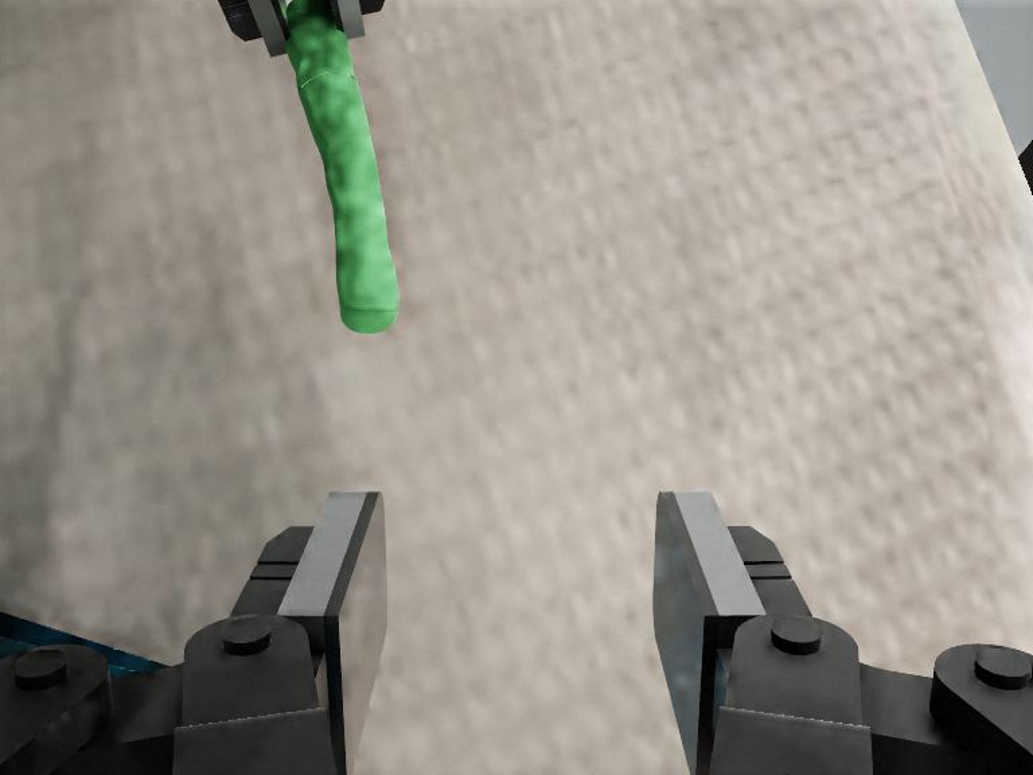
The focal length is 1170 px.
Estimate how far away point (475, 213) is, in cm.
30.8
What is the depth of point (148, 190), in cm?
31.0
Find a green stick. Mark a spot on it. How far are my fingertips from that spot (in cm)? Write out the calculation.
Where the fingertips would meet: pixel (520, 573), depth ≈ 15.7 cm
Green stick: pixel (351, 170), depth ≈ 27.5 cm
Ahead = object depth − fingertip depth = 27.5 − 15.7 = 11.8 cm
Right of the fingertips ≈ -3.9 cm
Down from the fingertips ≈ -7.6 cm
Distance = √(ahead² + right² + down²) = √(11.8² + (-3.9)² + (-7.6)²) = 14.6 cm
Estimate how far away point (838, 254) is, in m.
0.304
